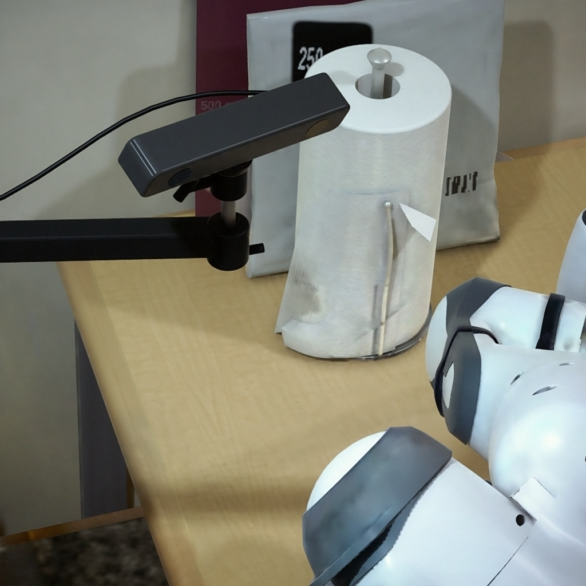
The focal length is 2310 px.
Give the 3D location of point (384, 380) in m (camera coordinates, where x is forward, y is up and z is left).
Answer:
(2.296, -0.087, -0.091)

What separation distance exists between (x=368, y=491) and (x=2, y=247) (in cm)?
39.2

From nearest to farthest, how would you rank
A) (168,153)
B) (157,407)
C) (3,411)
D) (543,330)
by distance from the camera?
(168,153)
(543,330)
(157,407)
(3,411)

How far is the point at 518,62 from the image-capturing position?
8.213ft

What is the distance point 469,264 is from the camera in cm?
243.5

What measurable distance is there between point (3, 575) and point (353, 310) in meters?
0.53

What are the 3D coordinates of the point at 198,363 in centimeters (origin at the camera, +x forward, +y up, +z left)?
(230.5, -7.0, 9.4)

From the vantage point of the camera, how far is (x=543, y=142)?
2.59 m

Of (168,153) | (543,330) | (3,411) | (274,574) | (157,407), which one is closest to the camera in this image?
(168,153)

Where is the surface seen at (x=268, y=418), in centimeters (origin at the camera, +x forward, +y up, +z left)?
(225.1, -12.2, 2.4)

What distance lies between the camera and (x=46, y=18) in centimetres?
226.3

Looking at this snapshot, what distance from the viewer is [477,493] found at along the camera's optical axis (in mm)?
1340

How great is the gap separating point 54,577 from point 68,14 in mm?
634

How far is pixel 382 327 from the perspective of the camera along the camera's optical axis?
228.3 centimetres

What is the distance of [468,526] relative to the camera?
1.32 m

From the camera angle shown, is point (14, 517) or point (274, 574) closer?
point (274, 574)

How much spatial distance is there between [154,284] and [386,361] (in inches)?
10.26

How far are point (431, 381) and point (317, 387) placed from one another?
1.855 feet

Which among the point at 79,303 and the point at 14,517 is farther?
the point at 14,517

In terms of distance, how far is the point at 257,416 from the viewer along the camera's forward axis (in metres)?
2.25

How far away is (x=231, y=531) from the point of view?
7.010 feet

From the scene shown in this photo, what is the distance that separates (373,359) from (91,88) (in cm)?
39.5

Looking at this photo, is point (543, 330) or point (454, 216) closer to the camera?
point (543, 330)
